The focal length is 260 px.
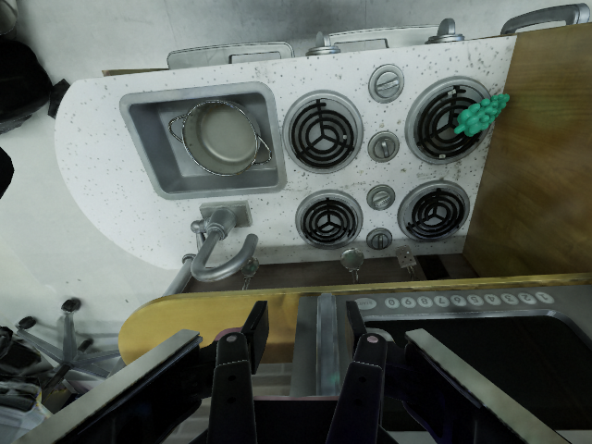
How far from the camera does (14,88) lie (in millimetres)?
909

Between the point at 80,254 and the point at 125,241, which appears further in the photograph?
the point at 80,254

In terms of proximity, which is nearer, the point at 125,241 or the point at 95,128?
the point at 95,128

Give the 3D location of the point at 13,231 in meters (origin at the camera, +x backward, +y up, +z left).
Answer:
(-1.367, -0.046, 1.323)

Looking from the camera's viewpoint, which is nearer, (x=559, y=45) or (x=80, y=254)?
(x=559, y=45)

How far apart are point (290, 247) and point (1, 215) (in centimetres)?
152.7

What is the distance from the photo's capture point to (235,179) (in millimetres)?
533

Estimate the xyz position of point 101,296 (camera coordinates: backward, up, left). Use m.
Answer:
(-1.562, -0.413, 1.067)

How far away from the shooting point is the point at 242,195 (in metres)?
0.513

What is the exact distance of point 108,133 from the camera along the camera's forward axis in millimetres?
476

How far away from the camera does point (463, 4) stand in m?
0.749

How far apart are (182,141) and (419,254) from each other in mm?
515

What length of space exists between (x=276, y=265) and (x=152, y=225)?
267 millimetres

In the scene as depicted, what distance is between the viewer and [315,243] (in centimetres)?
54.4

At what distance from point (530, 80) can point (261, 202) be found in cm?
44.8

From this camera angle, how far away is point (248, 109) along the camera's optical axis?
0.495 m

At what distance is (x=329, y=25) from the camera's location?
81.6 cm

